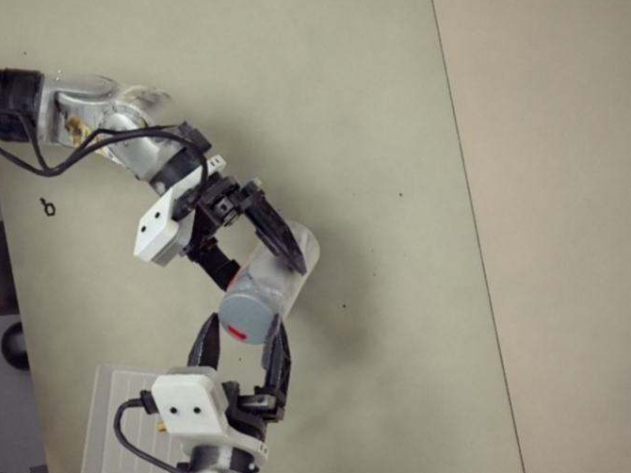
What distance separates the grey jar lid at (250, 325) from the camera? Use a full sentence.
Relative to the camera, the grey jar lid at (250, 325) sits at a depth of 182 centimetres.

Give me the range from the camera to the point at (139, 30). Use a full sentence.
Relative to the camera, the point at (139, 30) sits at a depth of 197 centimetres.

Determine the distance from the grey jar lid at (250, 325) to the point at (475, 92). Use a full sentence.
The real-world distance between the grey jar lid at (250, 325) and the point at (475, 92) is approximately 29 centimetres.

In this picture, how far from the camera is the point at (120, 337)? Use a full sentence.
Measured from the camera, the point at (120, 337) is 195 centimetres away.

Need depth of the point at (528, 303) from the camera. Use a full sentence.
The range from the camera to the point at (528, 303) is 192 centimetres.

